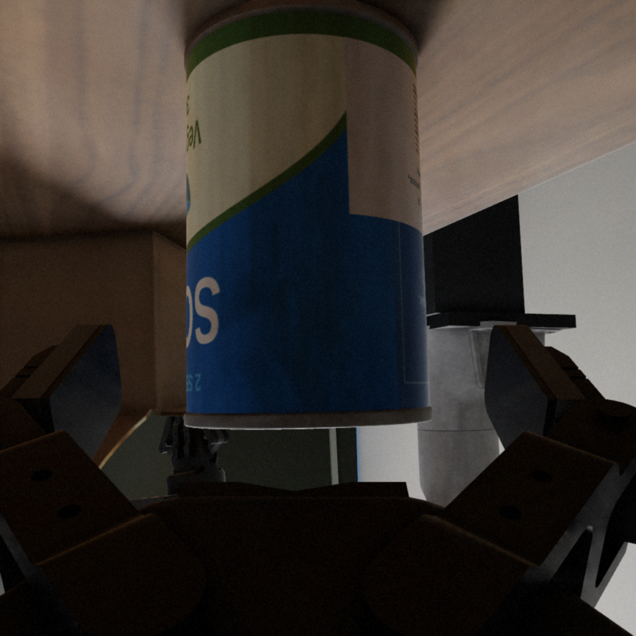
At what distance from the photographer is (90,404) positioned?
0.131m

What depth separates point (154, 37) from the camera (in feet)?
0.561

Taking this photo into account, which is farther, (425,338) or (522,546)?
(425,338)

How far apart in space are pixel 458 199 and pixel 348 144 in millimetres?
185

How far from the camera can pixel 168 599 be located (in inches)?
2.28

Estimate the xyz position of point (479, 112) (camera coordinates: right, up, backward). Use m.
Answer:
(0.056, 0.071, -0.222)

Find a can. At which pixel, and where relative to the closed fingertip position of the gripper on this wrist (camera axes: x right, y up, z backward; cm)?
(282, 237), offset (-0.5, 2.7, 0.7)

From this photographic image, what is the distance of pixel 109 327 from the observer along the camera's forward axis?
0.465 feet

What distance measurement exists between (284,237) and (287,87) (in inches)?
1.41

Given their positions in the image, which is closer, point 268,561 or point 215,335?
point 268,561

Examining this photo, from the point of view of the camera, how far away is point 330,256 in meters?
0.147

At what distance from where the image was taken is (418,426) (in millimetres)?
897

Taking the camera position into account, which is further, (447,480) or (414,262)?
(447,480)

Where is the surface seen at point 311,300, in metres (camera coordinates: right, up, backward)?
(-0.001, 0.004, -0.146)

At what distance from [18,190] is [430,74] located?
19.8 cm

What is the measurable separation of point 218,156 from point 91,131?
97mm

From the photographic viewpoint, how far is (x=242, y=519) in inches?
3.19

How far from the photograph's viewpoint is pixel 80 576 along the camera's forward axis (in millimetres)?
61
